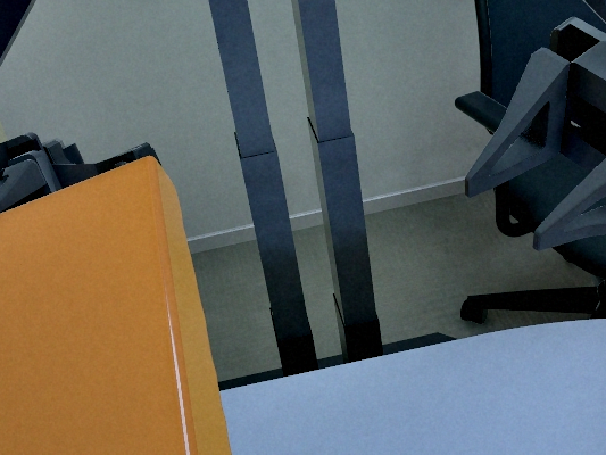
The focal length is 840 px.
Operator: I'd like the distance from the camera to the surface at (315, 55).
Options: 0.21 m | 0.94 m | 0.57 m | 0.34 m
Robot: 0.94 m
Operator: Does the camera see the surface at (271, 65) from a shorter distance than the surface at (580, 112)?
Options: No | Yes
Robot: No
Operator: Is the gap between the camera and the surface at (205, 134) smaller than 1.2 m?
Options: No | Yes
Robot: No
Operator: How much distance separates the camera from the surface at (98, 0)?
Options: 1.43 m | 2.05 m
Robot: 2.05 m
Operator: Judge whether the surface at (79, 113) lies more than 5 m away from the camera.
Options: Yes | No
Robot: No
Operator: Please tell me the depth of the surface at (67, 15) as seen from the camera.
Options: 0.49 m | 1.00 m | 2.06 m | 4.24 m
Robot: 2.06 m
